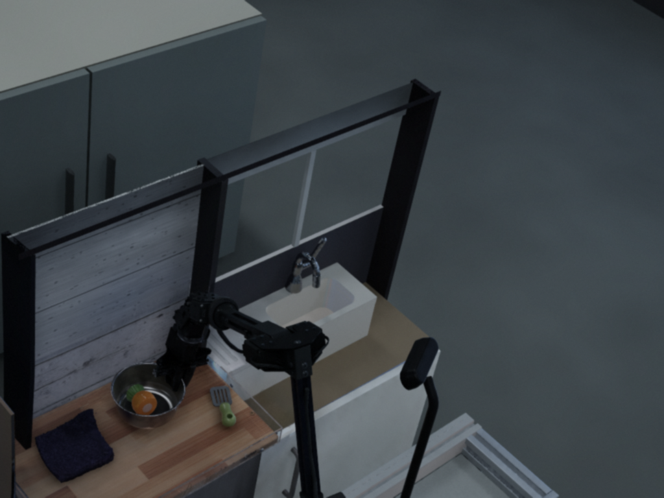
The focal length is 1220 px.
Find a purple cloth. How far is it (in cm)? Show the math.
Position in the image: (62, 453)
Endpoints: (44, 462), (101, 434)
Size in pixels = √((101 − 44)² + (462 − 434)²) = 64 px
Real size ≈ 9.8 cm
Depth = focal length × real size ÷ size in pixels = 1220 × 9.8 ÷ 64 = 186.8 cm
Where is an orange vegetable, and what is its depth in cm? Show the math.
Position in the image: (134, 393)
Endpoints: (129, 388), (152, 411)
Size in pixels = √((152 − 129)² + (411 − 388)²) = 33 px
Real size ≈ 5.2 cm
Depth = focal length × real size ÷ size in pixels = 1220 × 5.2 ÷ 33 = 192.2 cm
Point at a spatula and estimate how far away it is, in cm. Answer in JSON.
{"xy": [224, 410], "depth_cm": 197.0}
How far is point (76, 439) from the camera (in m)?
1.88
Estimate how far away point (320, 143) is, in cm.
202.6
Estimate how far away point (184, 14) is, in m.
2.56
